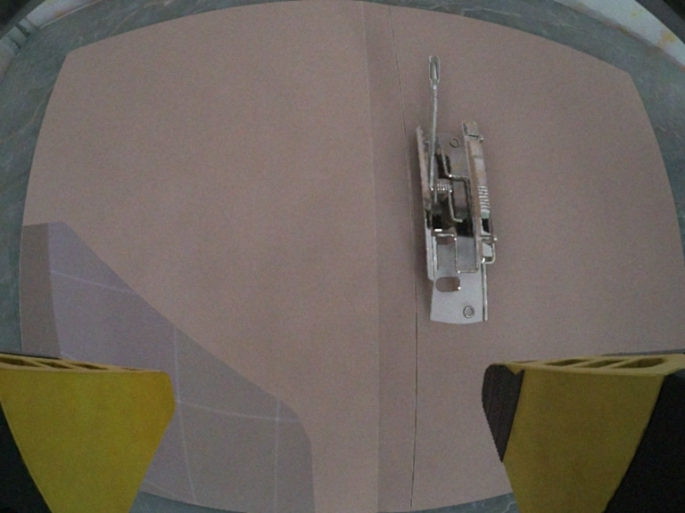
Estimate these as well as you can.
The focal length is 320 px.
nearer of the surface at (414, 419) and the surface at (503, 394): surface at (503, 394)
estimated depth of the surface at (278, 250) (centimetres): 14.7
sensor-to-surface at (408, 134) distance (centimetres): 15.7
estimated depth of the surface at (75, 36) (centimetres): 19.2
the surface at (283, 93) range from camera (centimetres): 15.7
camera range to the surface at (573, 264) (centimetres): 15.2
